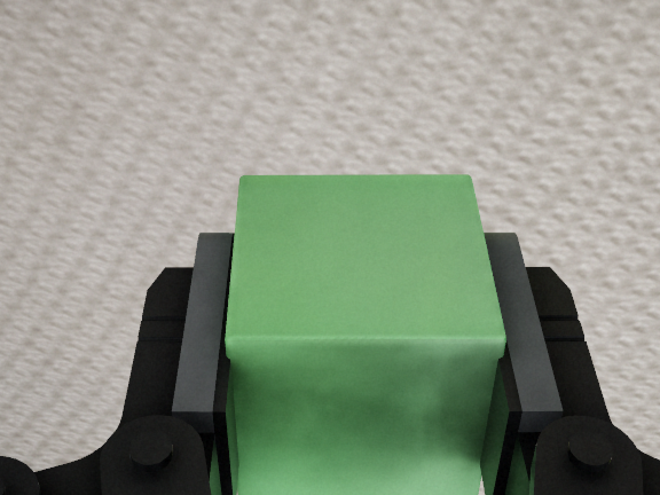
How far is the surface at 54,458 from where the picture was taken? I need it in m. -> 0.411
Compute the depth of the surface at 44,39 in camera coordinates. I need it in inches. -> 11.3
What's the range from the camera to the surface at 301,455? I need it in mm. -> 139
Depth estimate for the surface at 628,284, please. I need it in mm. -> 344
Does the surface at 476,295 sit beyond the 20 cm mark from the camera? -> no
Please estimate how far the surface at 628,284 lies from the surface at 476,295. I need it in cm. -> 23.0
